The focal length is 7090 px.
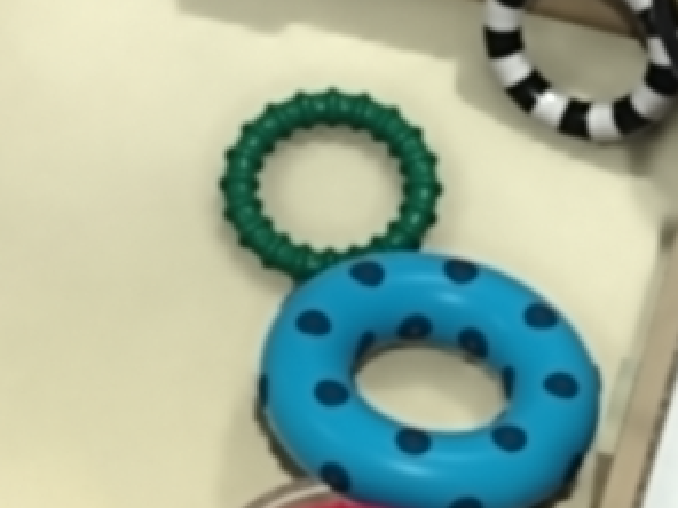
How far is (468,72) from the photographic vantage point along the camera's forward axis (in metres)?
2.023

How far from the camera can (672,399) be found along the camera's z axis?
6.492ft

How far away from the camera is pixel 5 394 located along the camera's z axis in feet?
6.462

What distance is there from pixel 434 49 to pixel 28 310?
14.3cm

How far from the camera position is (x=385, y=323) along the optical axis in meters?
1.957

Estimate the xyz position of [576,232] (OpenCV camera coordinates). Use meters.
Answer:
(0.067, -0.006, 1.999)

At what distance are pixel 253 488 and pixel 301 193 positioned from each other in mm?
94

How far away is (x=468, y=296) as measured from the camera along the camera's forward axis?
6.431 ft

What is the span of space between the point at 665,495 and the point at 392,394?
81 mm

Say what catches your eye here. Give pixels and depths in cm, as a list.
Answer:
- blue ring [308, 378]: 192.5 cm
- dark green ring [388, 129]: 200.2 cm

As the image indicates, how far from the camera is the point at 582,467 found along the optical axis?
6.441ft

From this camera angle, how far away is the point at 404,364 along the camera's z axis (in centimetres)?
197.7

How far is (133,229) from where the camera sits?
1996mm

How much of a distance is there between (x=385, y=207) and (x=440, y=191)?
0.056 feet

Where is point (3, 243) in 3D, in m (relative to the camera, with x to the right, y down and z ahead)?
(-0.094, -0.003, 1.992)
